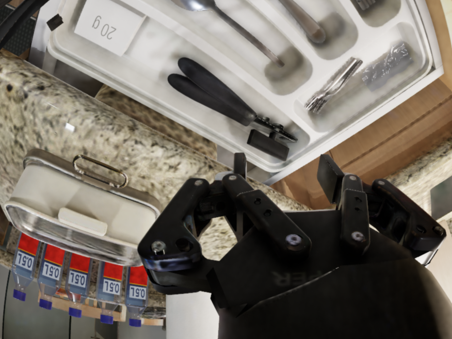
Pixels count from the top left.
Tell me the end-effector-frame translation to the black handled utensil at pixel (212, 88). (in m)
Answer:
left by 0.066, up by 0.044 and forward by 0.106
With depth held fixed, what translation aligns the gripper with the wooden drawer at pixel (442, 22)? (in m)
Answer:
right by 0.181 and up by 0.152
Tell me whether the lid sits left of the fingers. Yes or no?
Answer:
Yes
